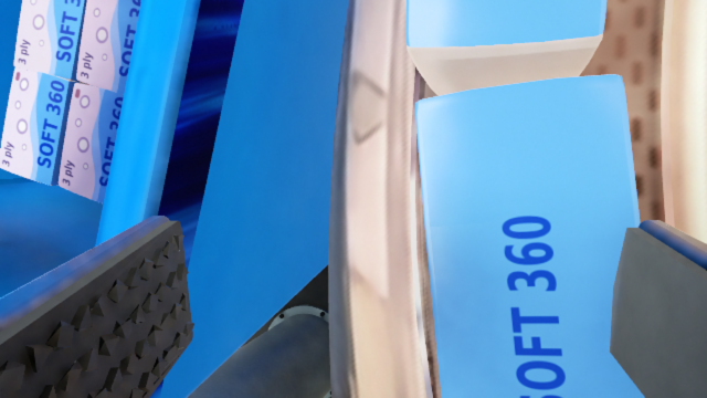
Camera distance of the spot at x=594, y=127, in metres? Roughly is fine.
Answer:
About 0.13 m
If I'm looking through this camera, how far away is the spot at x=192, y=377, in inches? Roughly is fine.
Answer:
About 12 in
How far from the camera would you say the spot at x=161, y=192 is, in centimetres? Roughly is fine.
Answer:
About 19 cm
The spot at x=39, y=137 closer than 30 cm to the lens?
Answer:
No
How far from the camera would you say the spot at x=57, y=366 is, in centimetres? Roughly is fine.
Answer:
About 6 cm
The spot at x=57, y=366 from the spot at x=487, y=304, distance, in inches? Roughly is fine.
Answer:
About 4 in
